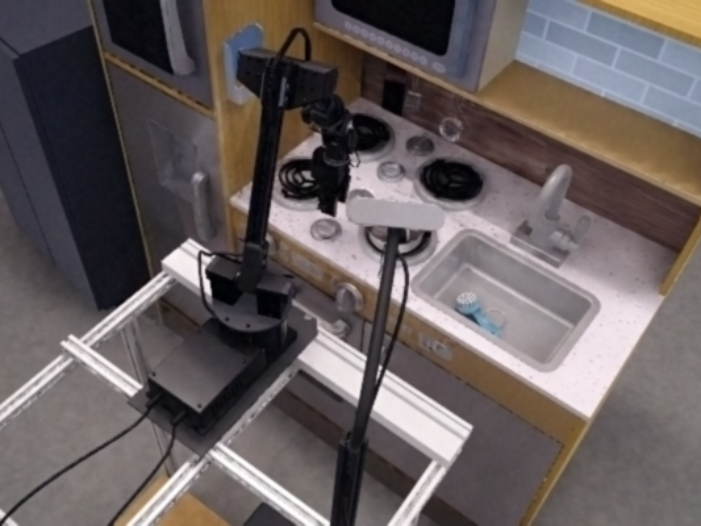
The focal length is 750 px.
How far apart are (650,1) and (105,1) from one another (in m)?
0.807

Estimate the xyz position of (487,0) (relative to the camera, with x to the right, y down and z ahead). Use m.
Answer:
(0.186, -0.358, 1.021)

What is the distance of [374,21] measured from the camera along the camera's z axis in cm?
117.6

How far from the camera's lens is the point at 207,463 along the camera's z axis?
91.0cm

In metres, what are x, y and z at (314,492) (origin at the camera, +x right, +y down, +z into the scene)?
(-0.076, 0.493, 1.603)

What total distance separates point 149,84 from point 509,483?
3.011 feet

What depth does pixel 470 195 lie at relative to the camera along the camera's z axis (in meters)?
1.315

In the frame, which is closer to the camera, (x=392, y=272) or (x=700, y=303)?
(x=392, y=272)

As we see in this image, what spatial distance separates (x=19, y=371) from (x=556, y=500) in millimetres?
1267

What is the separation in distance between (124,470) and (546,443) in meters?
0.932

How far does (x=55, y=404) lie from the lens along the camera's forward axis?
171.1cm

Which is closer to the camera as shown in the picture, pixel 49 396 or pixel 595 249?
pixel 595 249

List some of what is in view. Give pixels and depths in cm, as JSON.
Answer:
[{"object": "hanging round strainer", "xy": [446, 132], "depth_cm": 134.1}, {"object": "tap spout", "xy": [554, 182], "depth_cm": 108.5}, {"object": "grey fridge door", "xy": [169, 172], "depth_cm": 144.5}, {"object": "light blue brush", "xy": [471, 307], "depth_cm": 122.9}]

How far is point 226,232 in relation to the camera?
139.1 centimetres

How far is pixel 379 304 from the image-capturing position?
2.183 ft

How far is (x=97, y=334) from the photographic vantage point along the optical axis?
3.350 feet

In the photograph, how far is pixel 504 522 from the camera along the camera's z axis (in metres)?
1.388

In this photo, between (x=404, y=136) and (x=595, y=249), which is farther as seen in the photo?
(x=404, y=136)
